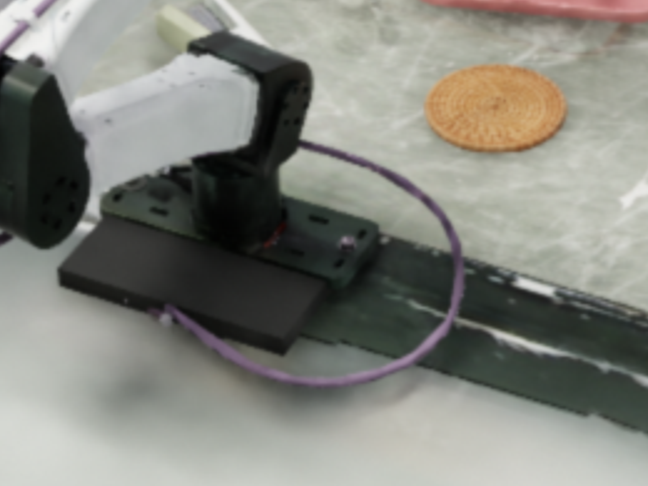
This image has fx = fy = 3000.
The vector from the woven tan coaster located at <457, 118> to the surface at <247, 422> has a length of 0.36 m.
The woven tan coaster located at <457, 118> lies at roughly 2.29 m from the camera.
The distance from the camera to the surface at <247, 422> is 2.04 m.
